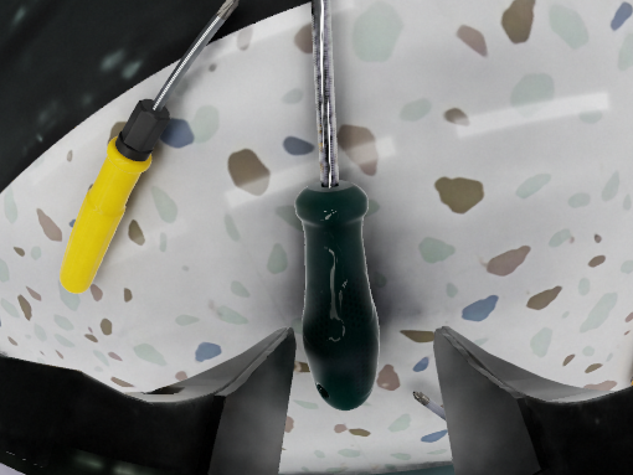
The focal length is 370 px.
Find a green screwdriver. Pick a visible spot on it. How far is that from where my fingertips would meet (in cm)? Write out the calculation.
Where the fingertips would meet: pixel (365, 319), depth ≈ 14.3 cm
Green screwdriver: pixel (346, 300), depth ≈ 12.7 cm
Forward = object depth − fingertip depth = 12.7 − 14.3 = -1.6 cm
Right of the fingertips ≈ -0.7 cm
Down from the fingertips ≈ -0.8 cm
Straight-line distance = √(forward² + right² + down²) = √((-1.6)² + (-0.7)² + (-0.8)²) = 1.9 cm
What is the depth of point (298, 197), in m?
0.12
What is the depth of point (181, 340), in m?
0.17
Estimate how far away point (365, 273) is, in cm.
13.1
